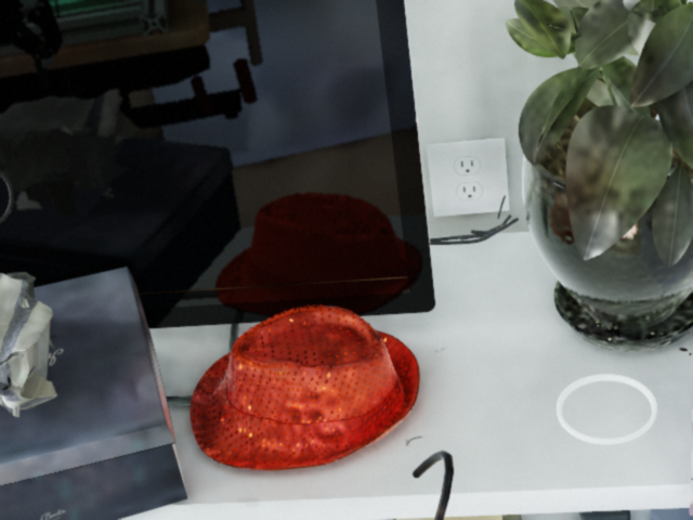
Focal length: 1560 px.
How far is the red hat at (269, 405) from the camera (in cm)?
178.6
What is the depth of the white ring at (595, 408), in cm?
166.8
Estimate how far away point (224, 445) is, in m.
1.714
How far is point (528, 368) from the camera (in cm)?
177.0
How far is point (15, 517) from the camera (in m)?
1.617
